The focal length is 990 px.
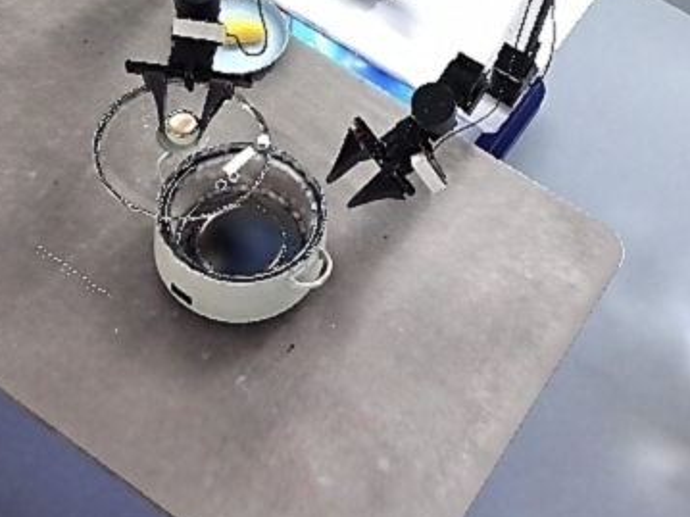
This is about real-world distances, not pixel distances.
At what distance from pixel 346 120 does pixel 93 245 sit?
0.465 m

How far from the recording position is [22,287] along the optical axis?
1493mm

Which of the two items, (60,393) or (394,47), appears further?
(394,47)

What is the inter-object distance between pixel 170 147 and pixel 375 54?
563 millimetres

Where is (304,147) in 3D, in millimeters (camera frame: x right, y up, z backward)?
(-67, 186, -1667)

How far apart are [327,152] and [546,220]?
15.14 inches

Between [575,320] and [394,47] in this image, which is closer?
[575,320]

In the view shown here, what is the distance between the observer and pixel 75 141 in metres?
1.626

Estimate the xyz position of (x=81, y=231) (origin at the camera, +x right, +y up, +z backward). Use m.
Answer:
(-0.394, 0.043, -1.547)

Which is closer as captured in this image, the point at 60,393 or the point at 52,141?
the point at 60,393

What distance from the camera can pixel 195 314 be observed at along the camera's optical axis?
1498 mm

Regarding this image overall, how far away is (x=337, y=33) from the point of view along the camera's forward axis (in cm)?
179.8

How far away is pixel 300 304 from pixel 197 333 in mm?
156

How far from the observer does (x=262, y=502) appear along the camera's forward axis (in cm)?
137.3

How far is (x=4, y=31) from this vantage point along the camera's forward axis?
5.648 ft

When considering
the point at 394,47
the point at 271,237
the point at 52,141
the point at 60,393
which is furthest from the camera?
the point at 394,47

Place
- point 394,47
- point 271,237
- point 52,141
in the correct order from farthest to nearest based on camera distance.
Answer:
point 394,47 > point 52,141 > point 271,237

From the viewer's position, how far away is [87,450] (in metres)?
1.386

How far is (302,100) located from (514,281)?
0.482 m

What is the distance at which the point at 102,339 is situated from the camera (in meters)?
1.465

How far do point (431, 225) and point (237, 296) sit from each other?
1.220ft

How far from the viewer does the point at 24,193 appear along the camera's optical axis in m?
1.570

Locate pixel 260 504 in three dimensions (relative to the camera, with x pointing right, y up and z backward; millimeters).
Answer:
(-109, -323, -1371)
